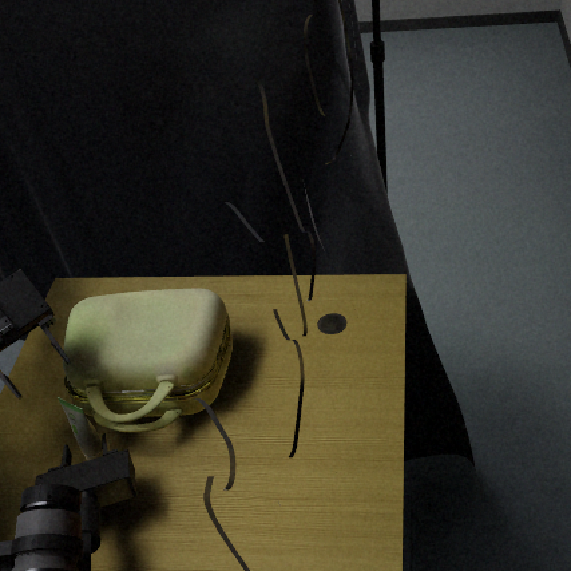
camera range to the pale yellow toiletry case seen at (x=147, y=338)	140 cm.
Distance (point (x=234, y=403), the pale yellow toiletry case seen at (x=147, y=338))	21 cm.
point (x=154, y=248) z-depth	231 cm.
point (x=169, y=198) observed depth	215 cm.
point (x=365, y=296) distance from lens	163 cm.
point (x=95, y=262) depth (from camera)	240 cm.
camera-to-point (x=234, y=403) distance	146 cm.
